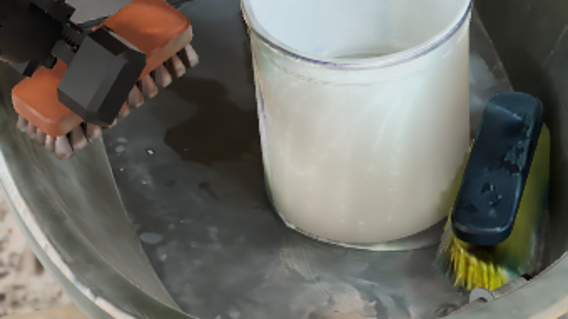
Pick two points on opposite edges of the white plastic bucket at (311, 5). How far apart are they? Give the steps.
Real size ≈ 16.5 cm
Edge pixels: (256, 80), (469, 80)
Size in the image = 469 − 256 = 213 px
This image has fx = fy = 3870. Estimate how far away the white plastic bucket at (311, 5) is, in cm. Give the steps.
Depth = focal length × real size ÷ size in the image = 3870 × 16.5 ÷ 213 = 299.8 cm
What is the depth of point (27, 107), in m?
2.838
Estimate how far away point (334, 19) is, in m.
3.080
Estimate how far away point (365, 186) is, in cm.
298.3
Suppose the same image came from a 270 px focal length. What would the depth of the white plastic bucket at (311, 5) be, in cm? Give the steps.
Depth = focal length × real size ÷ size in the image = 270 × 16.5 ÷ 213 = 20.9 cm
